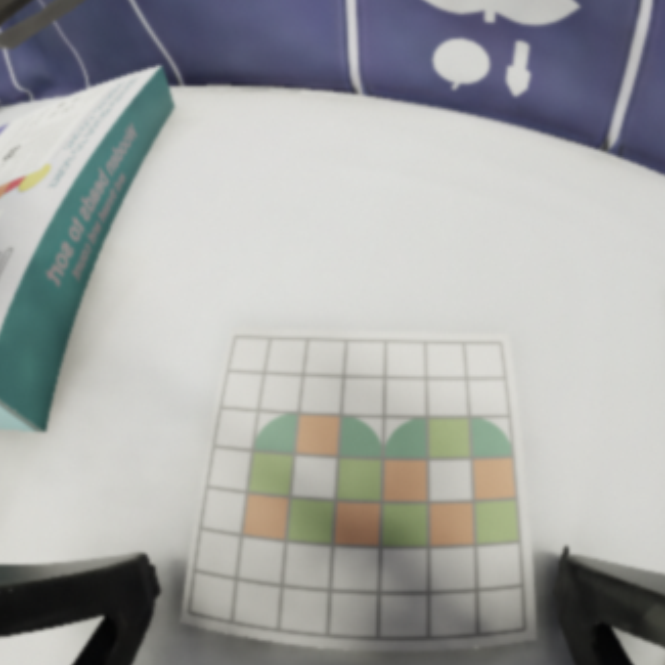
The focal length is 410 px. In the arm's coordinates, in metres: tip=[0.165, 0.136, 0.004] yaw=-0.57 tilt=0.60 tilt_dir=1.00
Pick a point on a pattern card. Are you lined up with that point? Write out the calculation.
Pattern card: at (338, 526)
Spot straight below the gripper: (353, 594)
Error right in the image ≈ -0.004 m
Error up in the image ≈ 0.017 m
Image right, in the arm's axes = (cos(yaw), sin(yaw)) = (cos(-0.57), sin(-0.57)) = (0.842, -0.540)
Image up, in the arm's axes = (-sin(yaw), cos(yaw)) = (0.540, 0.842)
Move = error right × image right + error up × image up = -0.004 × (0.842, -0.540) + 0.017 × (0.540, 0.842) = (0.006, 0.016) m
Goal = tip + move = (0.165, 0.136) + (0.006, 0.016) = (0.171, 0.152) m
Distance to move = √(0.006² + 0.016²) = 0.017 m
Lined up (within 0.02 m)? 0.017 < 0.02, so yes
